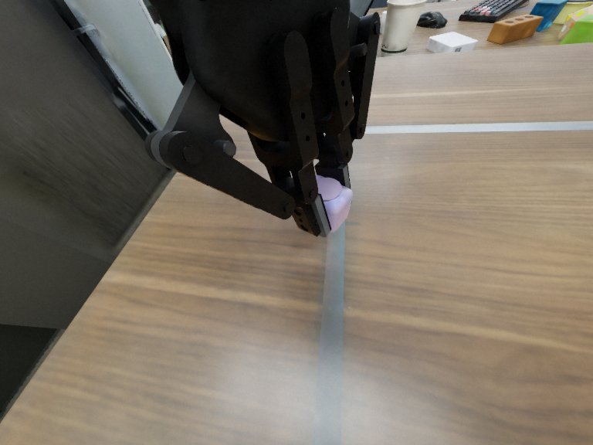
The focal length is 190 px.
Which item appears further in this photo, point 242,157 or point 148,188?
point 148,188

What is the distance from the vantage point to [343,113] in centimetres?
9.5

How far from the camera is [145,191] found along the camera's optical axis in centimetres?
139.6

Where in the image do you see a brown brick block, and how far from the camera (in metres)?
(516, 25), 0.487 metres

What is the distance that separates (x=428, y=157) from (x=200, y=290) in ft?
0.942

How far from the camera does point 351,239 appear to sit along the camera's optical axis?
0.183 metres

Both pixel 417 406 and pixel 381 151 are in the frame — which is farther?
pixel 381 151

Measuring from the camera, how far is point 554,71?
1.023 feet

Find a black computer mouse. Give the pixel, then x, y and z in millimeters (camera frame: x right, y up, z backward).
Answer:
(435, 22), at (448, 647, -622)

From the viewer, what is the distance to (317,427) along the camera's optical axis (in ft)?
0.380

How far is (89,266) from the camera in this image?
42.66 inches

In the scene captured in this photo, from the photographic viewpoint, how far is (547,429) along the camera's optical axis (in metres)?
0.107

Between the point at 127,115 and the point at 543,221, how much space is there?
182.8 cm

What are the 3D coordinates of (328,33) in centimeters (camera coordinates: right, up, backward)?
(1.2, 7.0, -7.1)

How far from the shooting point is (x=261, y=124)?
74mm

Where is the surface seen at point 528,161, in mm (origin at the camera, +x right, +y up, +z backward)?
(257, 68, -214)

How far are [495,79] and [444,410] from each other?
46.7 cm

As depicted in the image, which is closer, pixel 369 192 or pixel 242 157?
pixel 369 192

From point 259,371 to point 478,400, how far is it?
136 mm
